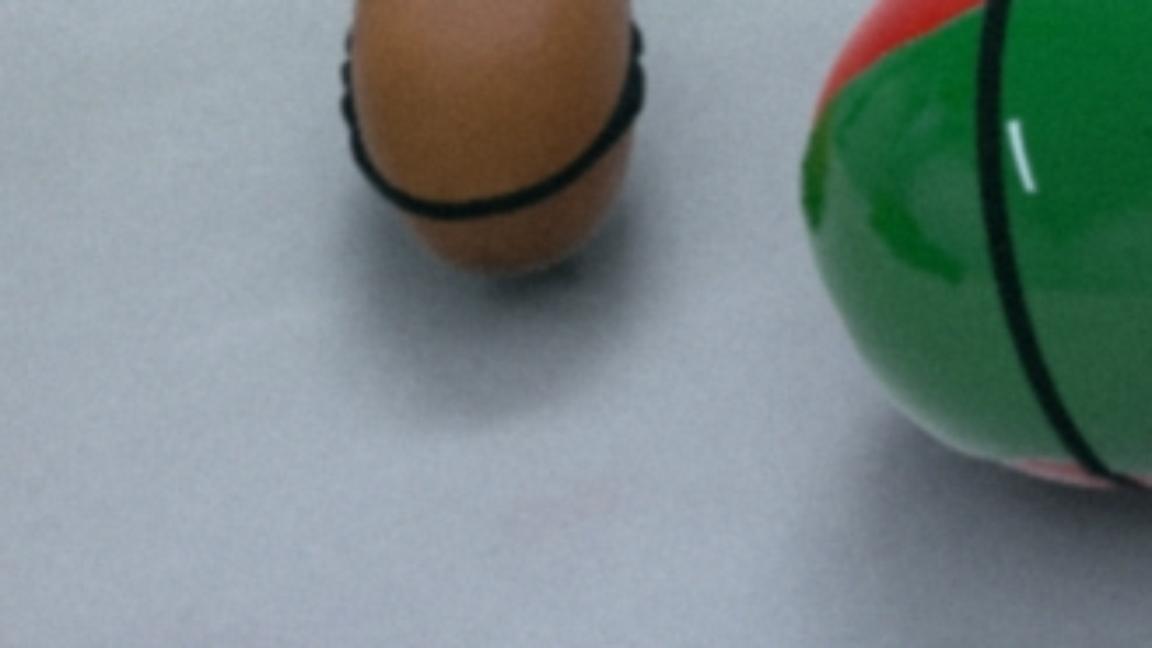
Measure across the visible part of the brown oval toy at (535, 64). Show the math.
True size ~ 2.3 cm
Edges: (344, 64), (639, 64)
Size in pixels = 639 - 344 = 295 px
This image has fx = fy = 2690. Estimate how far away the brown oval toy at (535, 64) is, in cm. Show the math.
Distance from the camera = focal length * true size / size in pixels = 2690 * 2.3 / 295 = 21.0 cm
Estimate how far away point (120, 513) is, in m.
0.185
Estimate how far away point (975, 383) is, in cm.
15.7
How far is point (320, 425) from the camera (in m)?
0.192
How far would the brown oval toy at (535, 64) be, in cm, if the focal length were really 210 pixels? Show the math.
Distance from the camera = focal length * true size / size in pixels = 210 * 2.3 / 295 = 1.6 cm
